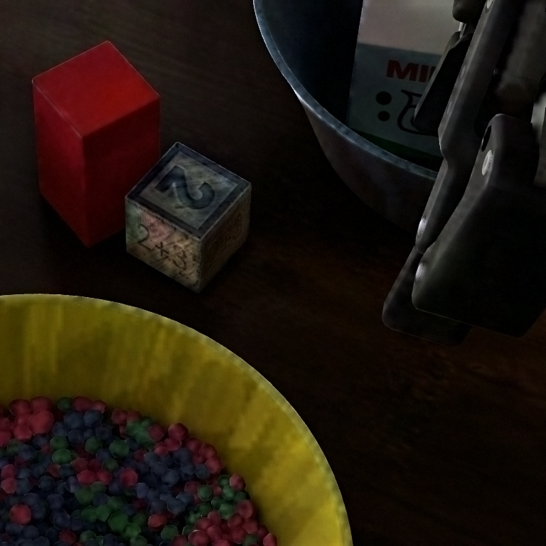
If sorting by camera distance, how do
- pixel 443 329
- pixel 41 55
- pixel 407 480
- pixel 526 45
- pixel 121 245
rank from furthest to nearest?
pixel 41 55 > pixel 121 245 > pixel 407 480 > pixel 443 329 > pixel 526 45

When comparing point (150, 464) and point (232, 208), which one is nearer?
point (150, 464)

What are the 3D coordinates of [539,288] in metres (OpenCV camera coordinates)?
(0.058, 0.003, 0.424)

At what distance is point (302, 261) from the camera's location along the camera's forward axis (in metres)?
0.662

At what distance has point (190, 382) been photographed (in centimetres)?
56.8

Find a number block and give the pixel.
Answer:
[198,212]

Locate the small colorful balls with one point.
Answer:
(136, 498)

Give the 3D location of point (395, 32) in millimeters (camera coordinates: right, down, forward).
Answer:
(40, -79, 643)

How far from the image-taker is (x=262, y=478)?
0.560 metres

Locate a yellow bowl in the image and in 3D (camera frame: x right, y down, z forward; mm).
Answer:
[226,389], at (-13, 33, 562)

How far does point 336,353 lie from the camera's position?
2.101 feet

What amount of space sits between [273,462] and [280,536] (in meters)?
0.021

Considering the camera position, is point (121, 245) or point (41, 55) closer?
point (121, 245)

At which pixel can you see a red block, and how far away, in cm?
(77, 170), 63.1 cm

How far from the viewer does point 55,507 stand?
0.566m

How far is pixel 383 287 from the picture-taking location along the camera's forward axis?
2.155 ft

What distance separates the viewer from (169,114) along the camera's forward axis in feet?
2.284

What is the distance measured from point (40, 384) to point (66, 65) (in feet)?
0.363

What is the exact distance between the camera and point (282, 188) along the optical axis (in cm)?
67.9

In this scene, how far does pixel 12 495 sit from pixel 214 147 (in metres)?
0.171

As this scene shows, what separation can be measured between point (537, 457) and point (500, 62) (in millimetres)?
212
